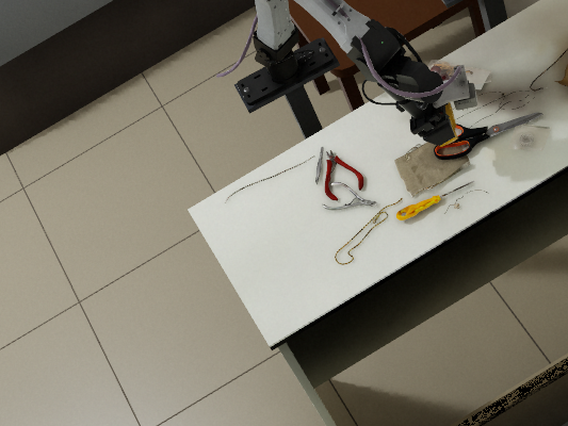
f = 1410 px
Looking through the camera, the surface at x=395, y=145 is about two hundred seventy-four centimetres away.
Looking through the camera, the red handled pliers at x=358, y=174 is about two hundred seventy-two centimetres away.
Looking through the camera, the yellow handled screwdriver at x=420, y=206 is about two hundred sixty-three centimetres away.
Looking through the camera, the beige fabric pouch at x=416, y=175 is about two hundred sixty-nine centimetres away.
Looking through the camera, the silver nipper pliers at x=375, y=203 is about two hundred sixty-eight centimetres away.
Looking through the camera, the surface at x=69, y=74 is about three hundred ninety-five centimetres away.
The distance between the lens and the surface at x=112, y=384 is three hundred fifty-two centimetres.
